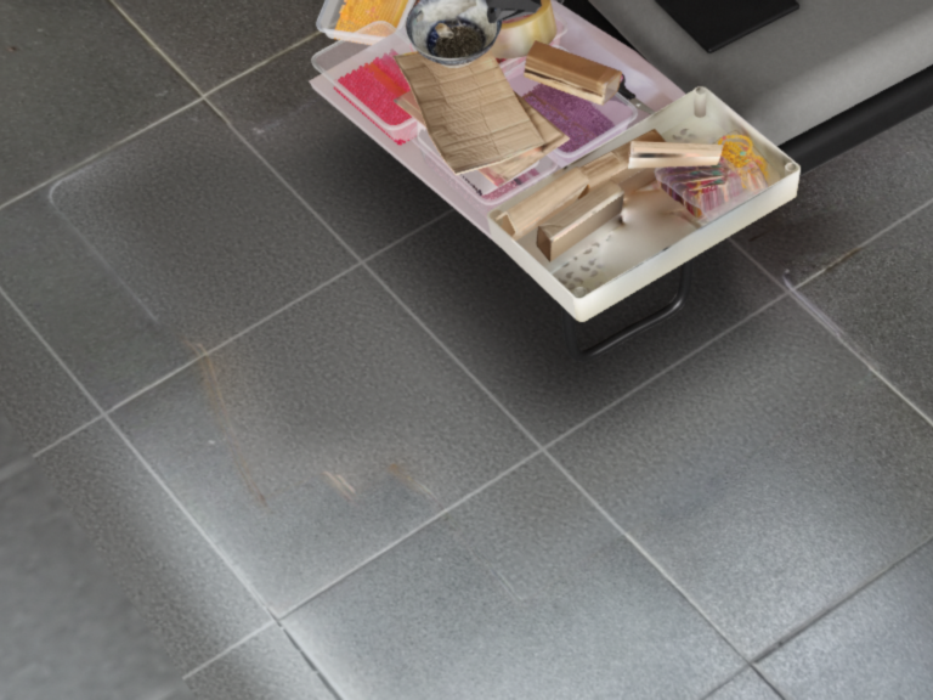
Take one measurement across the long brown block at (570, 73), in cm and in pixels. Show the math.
Real size ≈ 12.5 cm
Edge pixels: (526, 57), (618, 90)
Size in pixels = √((618 − 526)² + (90 − 57)²) = 98 px
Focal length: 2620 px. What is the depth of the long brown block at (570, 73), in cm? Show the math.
Depth = focal length × real size ÷ size in pixels = 2620 × 12.5 ÷ 98 = 334.2 cm
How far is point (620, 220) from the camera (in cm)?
325.7
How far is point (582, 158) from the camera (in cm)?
327.7
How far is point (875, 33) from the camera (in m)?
3.455
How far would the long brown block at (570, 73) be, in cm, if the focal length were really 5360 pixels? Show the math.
Depth = focal length × real size ÷ size in pixels = 5360 × 12.5 ÷ 98 = 683.7 cm
